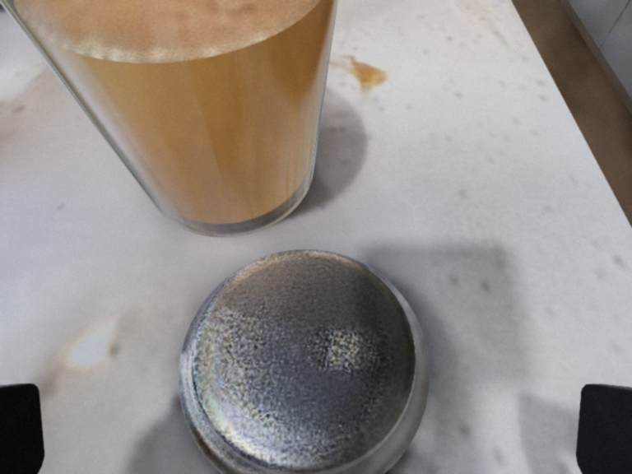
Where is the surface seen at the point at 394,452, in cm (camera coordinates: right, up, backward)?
(2.0, -5.5, -11.1)

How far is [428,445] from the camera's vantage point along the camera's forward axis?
11.5cm

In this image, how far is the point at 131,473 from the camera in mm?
111

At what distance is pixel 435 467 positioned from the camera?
11.2cm

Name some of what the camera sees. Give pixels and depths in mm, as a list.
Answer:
- round steel lid (318, 402): 107 mm

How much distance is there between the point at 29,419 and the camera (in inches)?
2.74

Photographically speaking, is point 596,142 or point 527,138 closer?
point 527,138

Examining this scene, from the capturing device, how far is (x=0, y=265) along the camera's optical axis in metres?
0.14

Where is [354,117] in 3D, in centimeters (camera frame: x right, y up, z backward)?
(1.5, 4.8, -17.6)

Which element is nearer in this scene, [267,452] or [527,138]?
[267,452]

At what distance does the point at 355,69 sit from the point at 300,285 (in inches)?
4.39

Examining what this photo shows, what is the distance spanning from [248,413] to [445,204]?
0.10m

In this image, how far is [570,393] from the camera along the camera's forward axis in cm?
12.1

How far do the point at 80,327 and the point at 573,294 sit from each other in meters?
0.15

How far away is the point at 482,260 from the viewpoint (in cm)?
14.3

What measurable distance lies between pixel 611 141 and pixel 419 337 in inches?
59.22

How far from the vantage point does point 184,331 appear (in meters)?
0.13

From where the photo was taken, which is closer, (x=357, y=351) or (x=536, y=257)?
(x=357, y=351)
